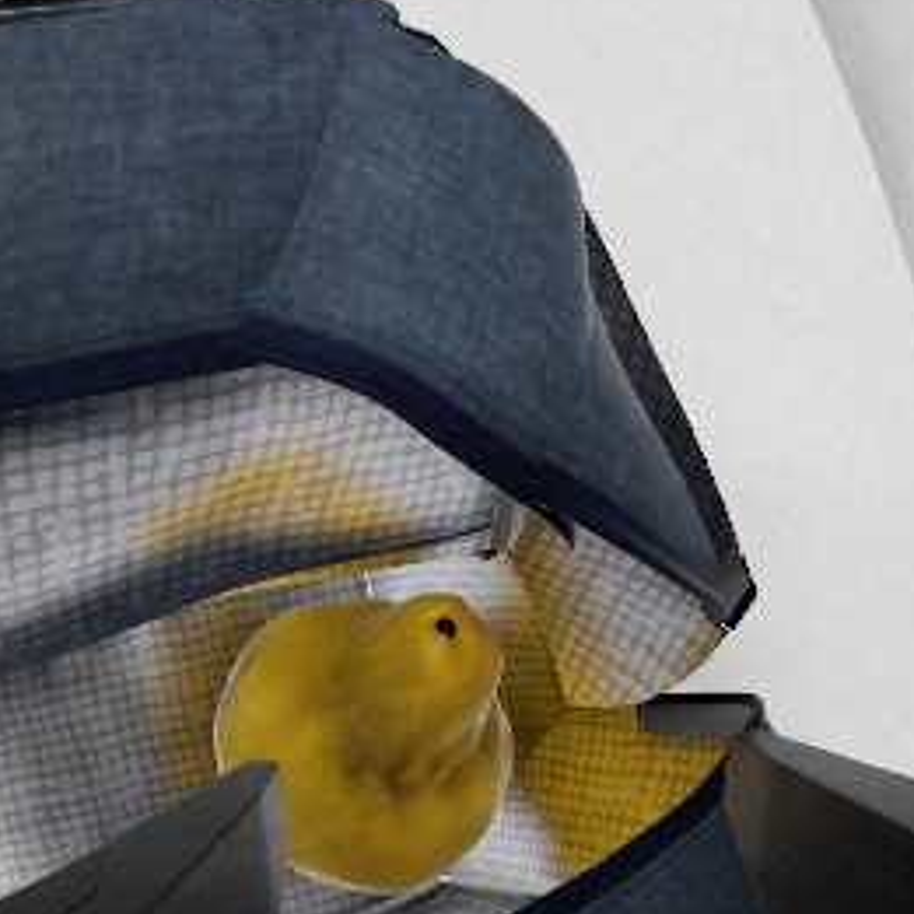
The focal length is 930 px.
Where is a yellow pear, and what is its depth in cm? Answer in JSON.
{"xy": [414, 744], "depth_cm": 18.0}
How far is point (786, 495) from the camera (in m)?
0.35
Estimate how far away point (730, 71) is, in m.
0.41
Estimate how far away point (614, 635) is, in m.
0.19
